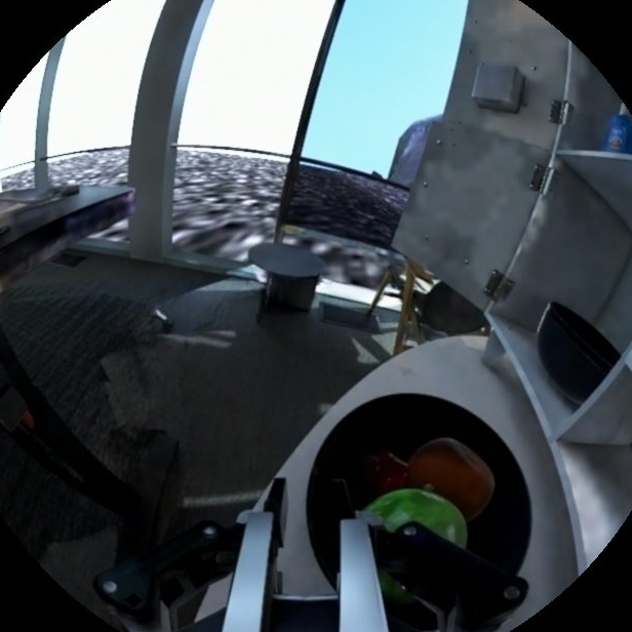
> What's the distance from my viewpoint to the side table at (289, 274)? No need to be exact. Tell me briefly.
Its depth is about 1.3 m.
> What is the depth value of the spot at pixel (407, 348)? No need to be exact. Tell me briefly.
It's 1.3 m away.
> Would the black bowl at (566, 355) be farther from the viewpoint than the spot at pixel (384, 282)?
no
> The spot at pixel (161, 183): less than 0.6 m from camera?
no
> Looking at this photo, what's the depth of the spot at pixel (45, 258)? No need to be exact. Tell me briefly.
0.1 m or so.
